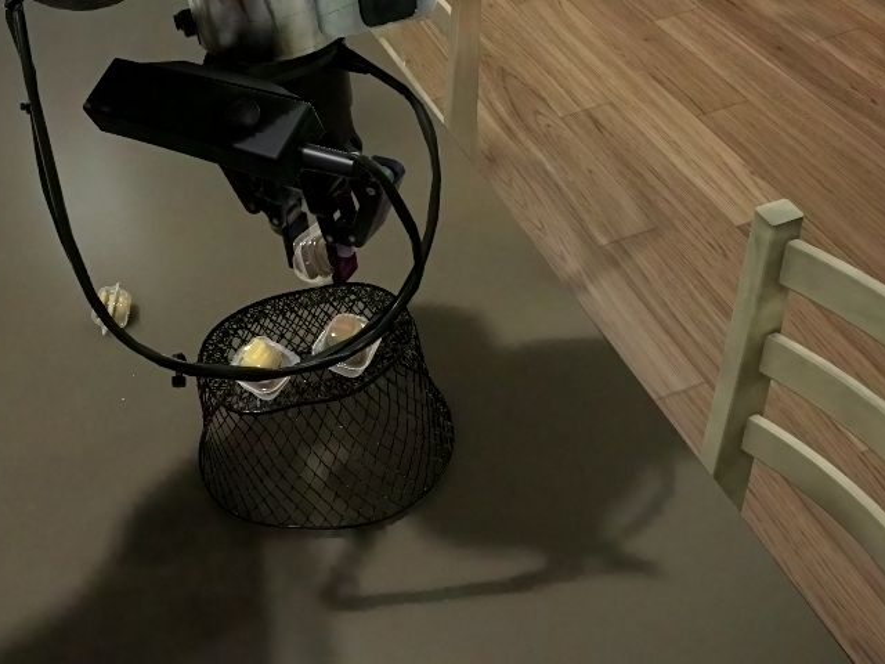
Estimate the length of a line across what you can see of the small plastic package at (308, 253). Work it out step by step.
True size ≈ 3.9 cm
Opposite edges: (302, 232), (319, 287)
Apparent size = √((319 − 302)² + (287 − 232)²) = 58 px
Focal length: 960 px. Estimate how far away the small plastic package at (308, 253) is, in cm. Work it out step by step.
Distance = focal length × true size ÷ apparent size = 960 × 3.9 ÷ 58 = 64.6 cm
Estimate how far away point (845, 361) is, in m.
1.87
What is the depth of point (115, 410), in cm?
79.4
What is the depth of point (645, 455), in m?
0.69
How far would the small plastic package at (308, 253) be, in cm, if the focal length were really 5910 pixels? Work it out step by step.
Distance = focal length × true size ÷ apparent size = 5910 × 3.9 ÷ 58 = 397.4 cm
